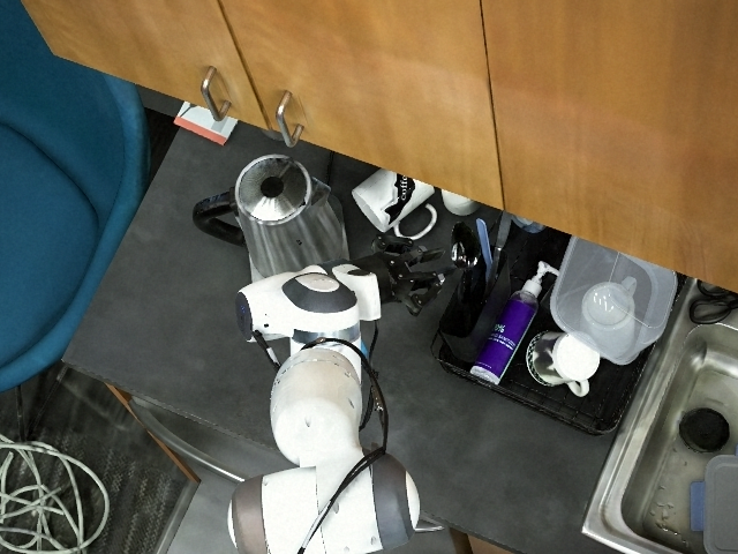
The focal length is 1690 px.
How far into the scene is the white mug at (385,209), counting from the camera? Answer in a sentence.
Answer:
The camera sees the white mug at (385,209) at a depth of 2.71m.
How far from the camera would you say the silver electric kettle at (296,202) is? Answer in a sentence.
Answer:
The range from the camera to the silver electric kettle at (296,202) is 2.55m.
Let me check the distance from the white mug at (385,209) to the silver electric kettle at (296,202). Answer in a sentence.
Answer:
As the crow flies, the white mug at (385,209) to the silver electric kettle at (296,202) is 0.21m.
What's nearer the camera in this picture, the surface at (216,133) or the surface at (657,203)? Answer in a sentence.
Answer:
The nearer to the camera, of the surface at (216,133) and the surface at (657,203), is the surface at (657,203).
Give me the range from the camera to the black dish rack at (495,387). Answer in a sentence.
Answer:
The black dish rack at (495,387) appears at a camera distance of 2.57m.
Quick one: depth of the surface at (502,494)? Answer in a sentence.
Answer:
In this image, the depth of the surface at (502,494) is roughly 2.60m.
the surface at (314,411) vs the surface at (462,237), which is further away
Answer in a sentence.
Answer:
Out of the surface at (314,411) and the surface at (462,237), the one further from the camera is the surface at (462,237).
What distance separates the surface at (239,300) from the camera? Answer in a sentence.
Answer:
By my estimate, the surface at (239,300) is 2.30m from the camera.
